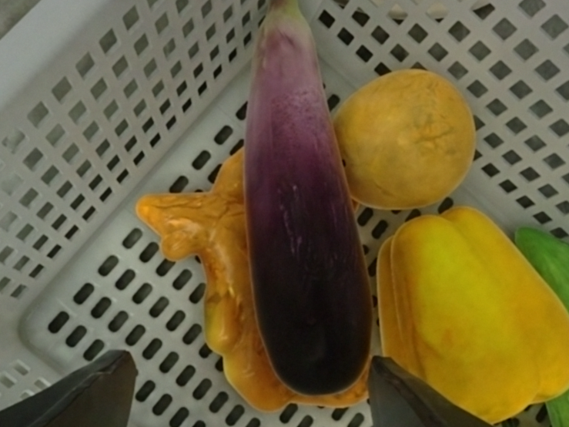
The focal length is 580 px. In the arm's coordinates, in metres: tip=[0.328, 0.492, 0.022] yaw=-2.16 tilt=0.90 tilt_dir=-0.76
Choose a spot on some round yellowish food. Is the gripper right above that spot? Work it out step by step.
Round yellowish food: pixel (395, 125)
Going straight down, the gripper lands at: (212, 330)
Error right in the image ~ 0.066 m
Error up in the image ~ 0.080 m
Image right, in the arm's axes = (cos(yaw), sin(yaw)) = (cos(-2.16), sin(-2.16)) = (-0.556, -0.831)
Image up, in the arm's axes = (-sin(yaw), cos(yaw)) = (0.831, -0.556)
Move = error right * image right + error up * image up = 0.066 * (-0.556, -0.831) + 0.080 * (0.831, -0.556) = (0.030, -0.099) m
Goal = tip + move = (0.328, 0.492) + (0.030, -0.099) = (0.358, 0.393) m
Length of the move = sqrt(0.030**2 + (-0.099)**2) = 0.103 m
Lined up (within 0.02 m)? 0.103 >= 0.02, so no
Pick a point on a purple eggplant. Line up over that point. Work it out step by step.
Purple eggplant: pixel (316, 227)
Going straight down, the gripper lands at: (212, 330)
Error right in the image ~ 0.032 m
Error up in the image ~ 0.038 m
Image right, in the arm's axes = (cos(yaw), sin(yaw)) = (cos(-2.16), sin(-2.16)) = (-0.556, -0.831)
Image up, in the arm's axes = (-sin(yaw), cos(yaw)) = (0.831, -0.556)
Move = error right * image right + error up * image up = 0.032 * (-0.556, -0.831) + 0.038 * (0.831, -0.556) = (0.014, -0.048) m
Goal = tip + move = (0.328, 0.492) + (0.014, -0.048) = (0.342, 0.444) m
Length of the move = sqrt(0.014**2 + (-0.048)**2) = 0.050 m
Lined up before the move (within 0.02 m)? 0.050 >= 0.02, so no
